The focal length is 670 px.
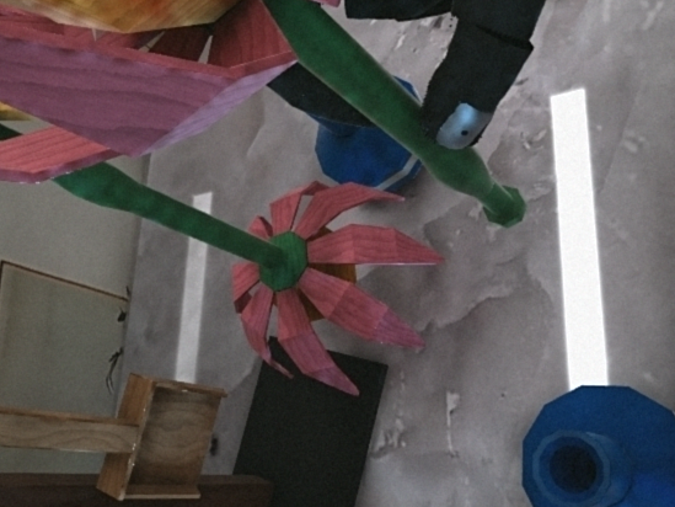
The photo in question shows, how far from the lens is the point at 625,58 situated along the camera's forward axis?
413mm

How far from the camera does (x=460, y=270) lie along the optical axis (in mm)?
435

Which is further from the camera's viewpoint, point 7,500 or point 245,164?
point 245,164

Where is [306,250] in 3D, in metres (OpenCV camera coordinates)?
(-0.017, -0.002, 0.372)

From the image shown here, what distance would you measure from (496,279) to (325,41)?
0.919ft

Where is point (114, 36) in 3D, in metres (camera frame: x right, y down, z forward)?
(-0.050, -0.049, 0.152)

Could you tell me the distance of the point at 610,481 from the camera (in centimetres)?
26.7

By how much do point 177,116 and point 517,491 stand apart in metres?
0.344

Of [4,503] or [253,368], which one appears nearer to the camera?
[4,503]

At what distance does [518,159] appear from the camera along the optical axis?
43.4cm

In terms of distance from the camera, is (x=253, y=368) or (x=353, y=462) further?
(x=253, y=368)

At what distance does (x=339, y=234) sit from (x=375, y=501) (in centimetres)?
17.8

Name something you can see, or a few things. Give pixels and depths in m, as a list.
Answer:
- vase [585,443]: 0.276 m
- scoop [170,458]: 0.349 m

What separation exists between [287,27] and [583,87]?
0.316 meters

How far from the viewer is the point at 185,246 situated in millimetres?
585

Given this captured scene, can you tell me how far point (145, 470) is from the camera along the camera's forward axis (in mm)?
338

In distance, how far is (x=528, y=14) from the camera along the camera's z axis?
0.183m

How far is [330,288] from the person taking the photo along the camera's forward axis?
362mm
